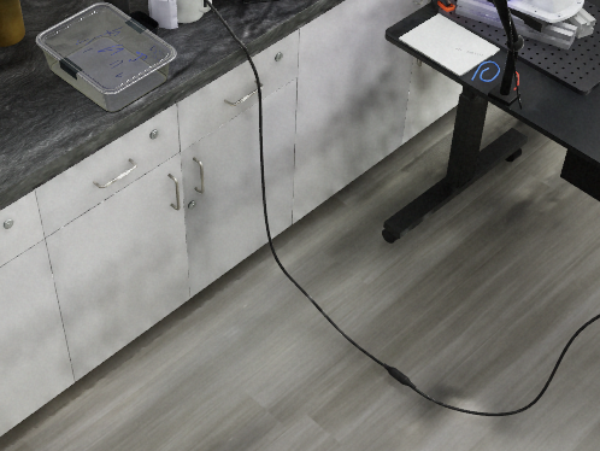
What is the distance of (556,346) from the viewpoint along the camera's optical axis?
306.4cm

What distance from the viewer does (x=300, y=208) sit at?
3.172m

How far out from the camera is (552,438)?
286.4cm

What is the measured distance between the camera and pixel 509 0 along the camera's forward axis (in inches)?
108.15

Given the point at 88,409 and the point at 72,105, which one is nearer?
the point at 72,105

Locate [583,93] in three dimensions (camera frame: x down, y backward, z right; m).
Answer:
(-0.311, -2.626, 0.668)

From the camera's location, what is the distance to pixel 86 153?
2327 millimetres

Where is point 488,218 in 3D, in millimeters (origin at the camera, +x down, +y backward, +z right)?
(-20, -3386, 575)

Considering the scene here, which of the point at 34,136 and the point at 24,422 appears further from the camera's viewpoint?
the point at 24,422

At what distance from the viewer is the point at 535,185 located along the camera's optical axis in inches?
137.48

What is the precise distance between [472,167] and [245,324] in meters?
0.851

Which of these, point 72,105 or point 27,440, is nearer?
point 72,105

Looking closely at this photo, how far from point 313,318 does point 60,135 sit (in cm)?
106.1

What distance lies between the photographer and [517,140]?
3490 mm

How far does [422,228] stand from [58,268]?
1270 mm

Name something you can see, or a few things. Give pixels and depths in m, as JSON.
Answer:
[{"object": "clear plastic container", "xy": [118, 64], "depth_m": 2.360}, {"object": "white cabinet door", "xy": [128, 271], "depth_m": 2.699}]

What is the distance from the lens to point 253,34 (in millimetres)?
2569

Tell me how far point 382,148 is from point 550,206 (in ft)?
1.816
